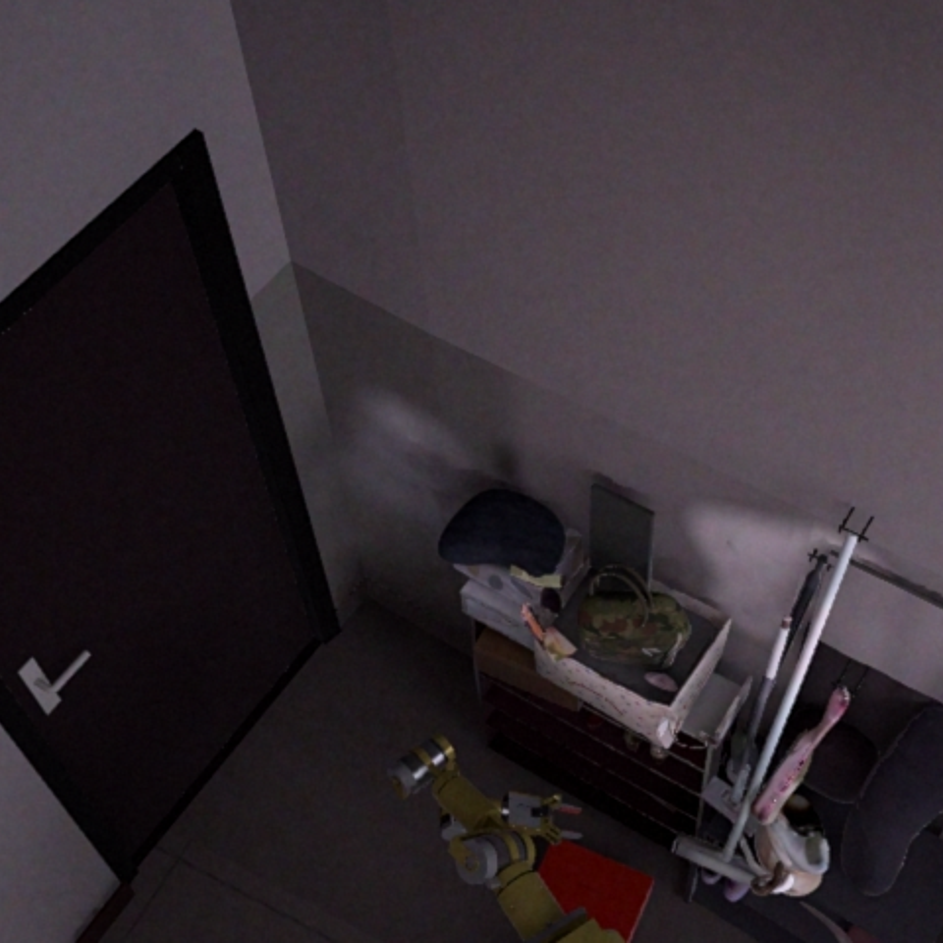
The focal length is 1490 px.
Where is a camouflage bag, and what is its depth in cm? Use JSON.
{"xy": [617, 637], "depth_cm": 341.4}
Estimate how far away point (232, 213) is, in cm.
321.6
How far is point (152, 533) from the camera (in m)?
3.600
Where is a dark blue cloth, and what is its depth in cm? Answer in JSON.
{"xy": [515, 537], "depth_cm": 356.3}
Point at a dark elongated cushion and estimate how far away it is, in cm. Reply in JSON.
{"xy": [908, 802], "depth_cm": 341.7}
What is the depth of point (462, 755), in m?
4.470
